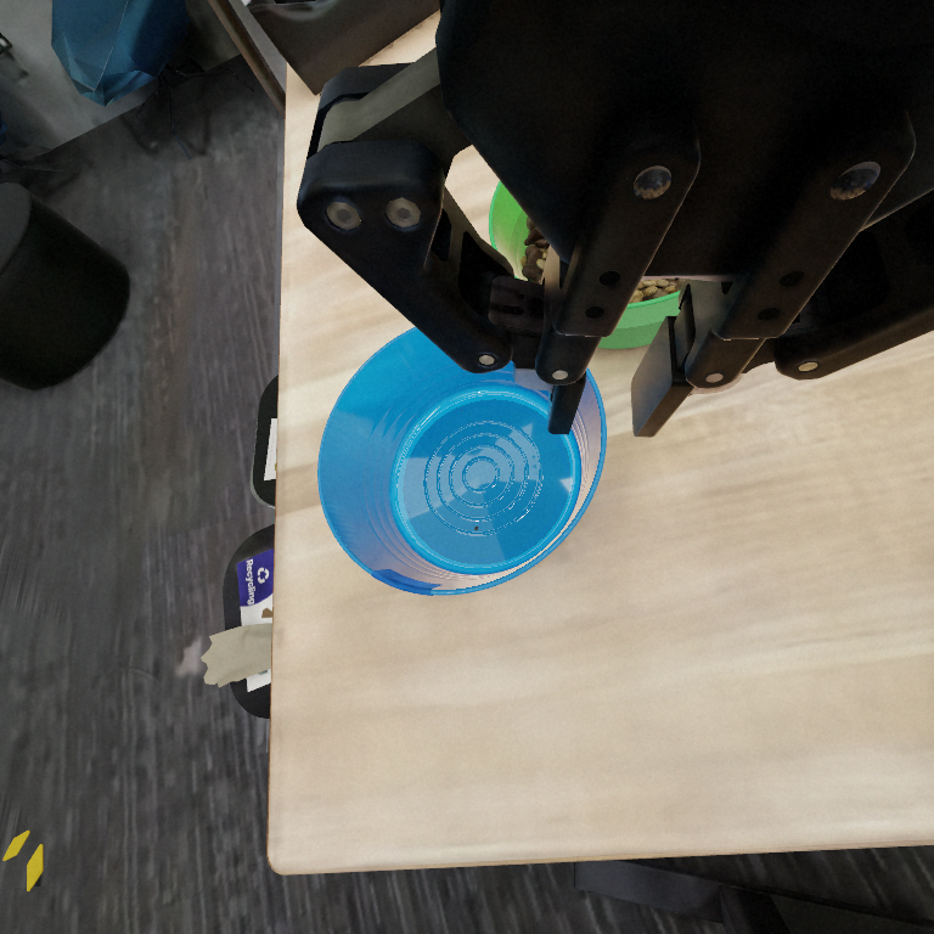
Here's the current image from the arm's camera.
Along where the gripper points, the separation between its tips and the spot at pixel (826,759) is 42 mm.
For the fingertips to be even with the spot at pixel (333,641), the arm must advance 89 mm.
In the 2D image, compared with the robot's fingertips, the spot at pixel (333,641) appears lower.
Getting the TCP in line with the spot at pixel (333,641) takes 114 mm left and 74 mm down.
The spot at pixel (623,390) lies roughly 72 mm from the fingertips.
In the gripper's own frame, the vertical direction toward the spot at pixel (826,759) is down.
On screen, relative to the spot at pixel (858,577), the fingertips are higher.
